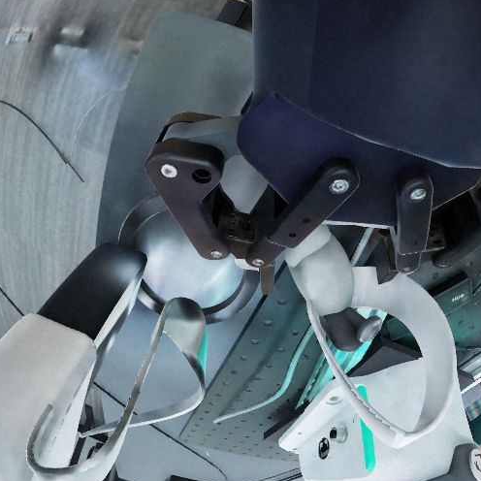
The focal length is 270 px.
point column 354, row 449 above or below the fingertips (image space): below
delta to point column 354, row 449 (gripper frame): 0.041 m to the right, 0.114 m down, 0.078 m forward
